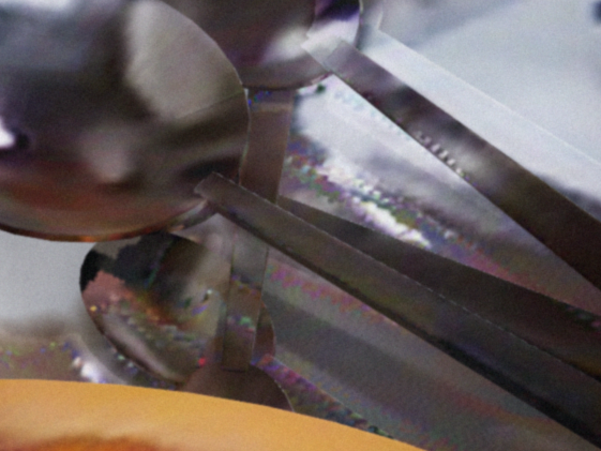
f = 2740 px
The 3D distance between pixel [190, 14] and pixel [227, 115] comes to 1.1in.
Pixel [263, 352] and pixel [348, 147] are 2.0in apart.
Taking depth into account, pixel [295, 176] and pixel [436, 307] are 2.1in apart.
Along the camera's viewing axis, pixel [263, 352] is 19.1in out.
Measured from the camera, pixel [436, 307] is 18.5in away.
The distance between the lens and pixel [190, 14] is 20.4in.
